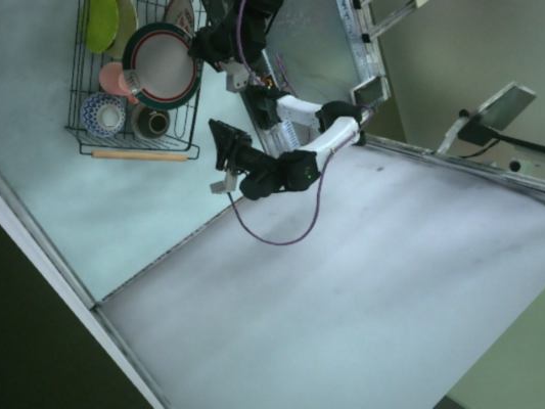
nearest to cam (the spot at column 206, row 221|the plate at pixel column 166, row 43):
plate at pixel column 166, row 43
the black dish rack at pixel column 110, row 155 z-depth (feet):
4.2
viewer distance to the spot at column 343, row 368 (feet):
3.8
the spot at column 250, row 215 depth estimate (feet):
5.8
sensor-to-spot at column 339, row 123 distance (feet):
4.3
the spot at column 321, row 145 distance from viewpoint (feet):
4.1
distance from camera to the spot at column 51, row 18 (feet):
4.3
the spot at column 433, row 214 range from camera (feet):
4.8
